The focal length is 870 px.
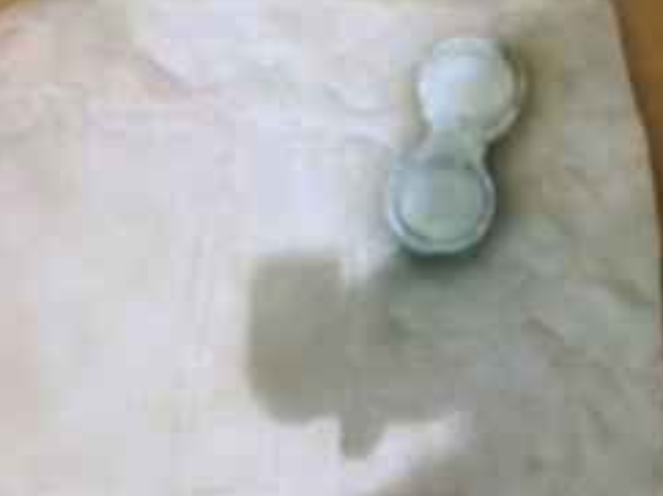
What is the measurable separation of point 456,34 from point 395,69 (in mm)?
22

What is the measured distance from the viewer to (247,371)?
24.2 centimetres

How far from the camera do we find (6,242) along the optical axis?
262 millimetres

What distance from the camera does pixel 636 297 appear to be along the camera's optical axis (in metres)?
0.23

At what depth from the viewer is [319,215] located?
25.4cm

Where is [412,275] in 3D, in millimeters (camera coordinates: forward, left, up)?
(246, -23, -8)

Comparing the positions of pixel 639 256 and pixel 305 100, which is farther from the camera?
pixel 305 100

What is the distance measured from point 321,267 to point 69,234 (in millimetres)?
75

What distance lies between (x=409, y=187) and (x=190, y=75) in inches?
3.25

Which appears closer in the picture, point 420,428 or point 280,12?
point 420,428

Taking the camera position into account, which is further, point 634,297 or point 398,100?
point 398,100

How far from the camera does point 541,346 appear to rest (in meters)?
0.23

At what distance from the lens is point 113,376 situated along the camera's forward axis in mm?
246

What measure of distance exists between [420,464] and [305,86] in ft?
0.38

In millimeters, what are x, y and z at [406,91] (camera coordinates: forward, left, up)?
(263, -23, 48)

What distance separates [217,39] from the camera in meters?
0.27

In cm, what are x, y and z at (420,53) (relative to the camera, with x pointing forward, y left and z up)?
(26.6, -2.8, 6.0)

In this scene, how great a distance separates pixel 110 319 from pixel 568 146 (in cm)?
14.0

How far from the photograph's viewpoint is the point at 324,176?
0.26 metres

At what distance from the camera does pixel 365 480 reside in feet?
0.76

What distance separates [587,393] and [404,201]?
0.233ft
